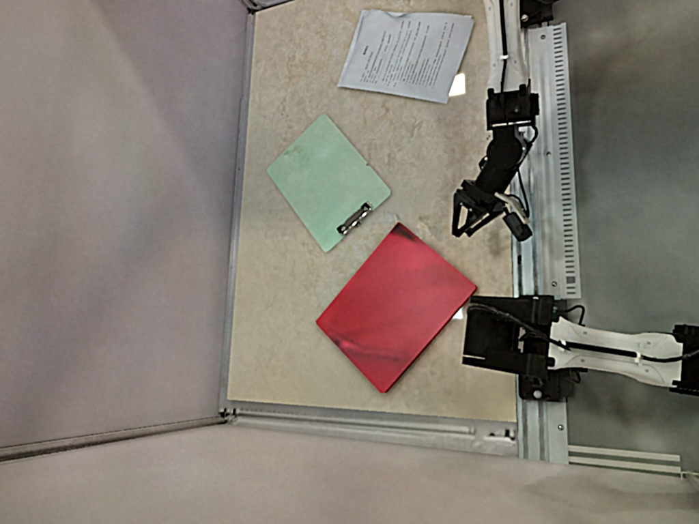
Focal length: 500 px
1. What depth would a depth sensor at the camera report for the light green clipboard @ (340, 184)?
~1246 mm.
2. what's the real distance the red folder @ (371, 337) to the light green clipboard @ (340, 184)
~388 mm.
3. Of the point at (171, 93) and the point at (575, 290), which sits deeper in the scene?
The point at (171, 93).
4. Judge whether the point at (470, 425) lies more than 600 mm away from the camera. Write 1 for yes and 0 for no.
1
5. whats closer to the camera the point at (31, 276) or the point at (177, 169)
The point at (31, 276).
